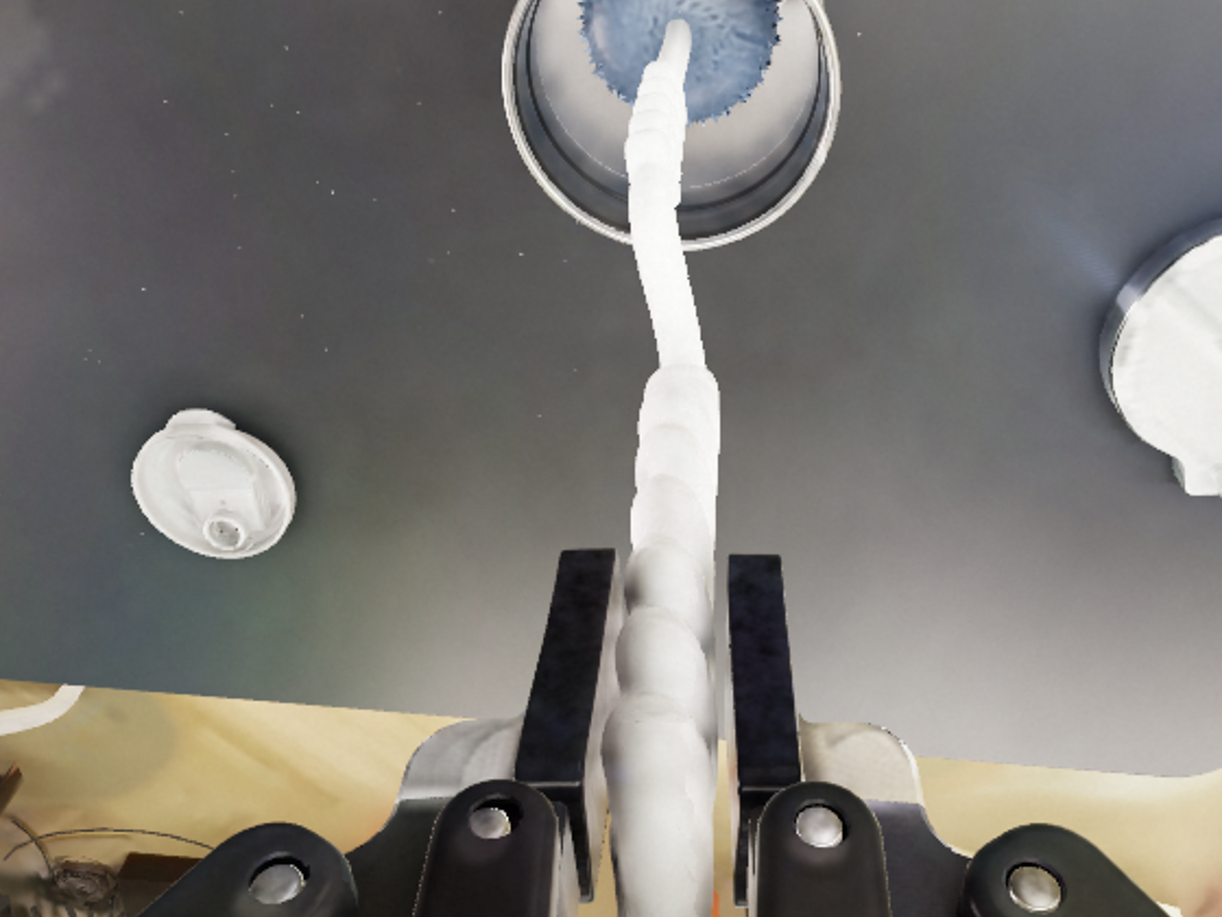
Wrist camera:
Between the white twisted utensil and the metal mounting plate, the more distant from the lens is the metal mounting plate.
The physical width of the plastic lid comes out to 8.6 cm.
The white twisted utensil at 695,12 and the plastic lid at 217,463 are 42.5 cm apart.
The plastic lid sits 59.3 cm from the camera.
